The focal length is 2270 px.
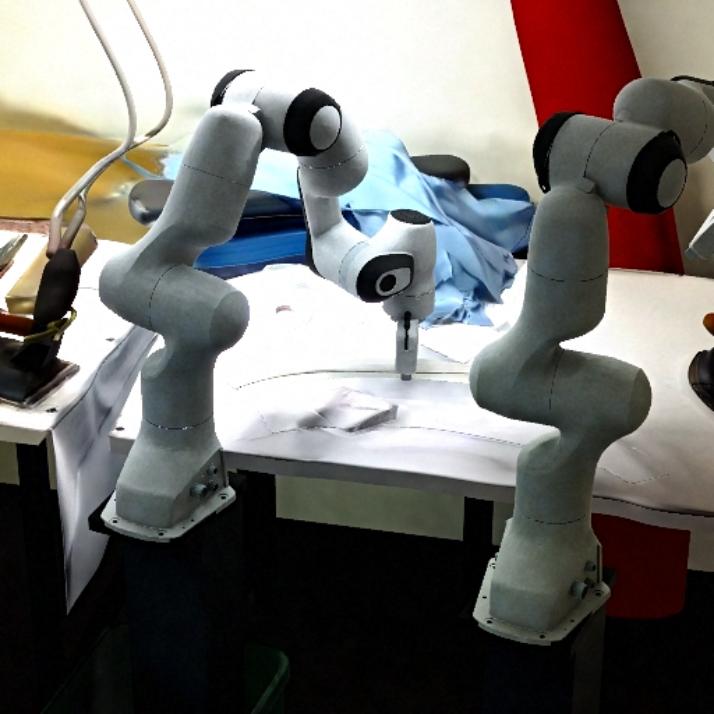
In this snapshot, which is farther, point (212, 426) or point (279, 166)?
point (279, 166)

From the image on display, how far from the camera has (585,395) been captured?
309.8 centimetres

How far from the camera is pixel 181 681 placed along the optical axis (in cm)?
365.3

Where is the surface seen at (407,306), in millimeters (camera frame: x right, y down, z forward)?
(84, -84, 3764)

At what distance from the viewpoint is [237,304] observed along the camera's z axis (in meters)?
3.306

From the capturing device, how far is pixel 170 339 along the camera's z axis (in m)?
3.339

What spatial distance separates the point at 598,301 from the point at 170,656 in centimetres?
101.7

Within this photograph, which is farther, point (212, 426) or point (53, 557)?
point (53, 557)

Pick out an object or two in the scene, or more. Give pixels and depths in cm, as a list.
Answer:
- steam iron [18, 373]: 369.1 cm
- long curved strip [225, 388]: 382.9 cm
- white tape roll [269, 310]: 403.4 cm

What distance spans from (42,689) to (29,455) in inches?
19.80

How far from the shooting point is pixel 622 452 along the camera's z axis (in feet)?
12.002

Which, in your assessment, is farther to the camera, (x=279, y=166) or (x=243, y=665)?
(x=279, y=166)

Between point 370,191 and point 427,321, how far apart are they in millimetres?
262

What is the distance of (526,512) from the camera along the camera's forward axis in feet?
10.590

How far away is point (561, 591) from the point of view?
320.7 cm

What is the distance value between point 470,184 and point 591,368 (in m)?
1.249

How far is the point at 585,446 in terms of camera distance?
3.137 metres

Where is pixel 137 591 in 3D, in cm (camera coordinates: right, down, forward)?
(-34.9, 37.3, 360.0)
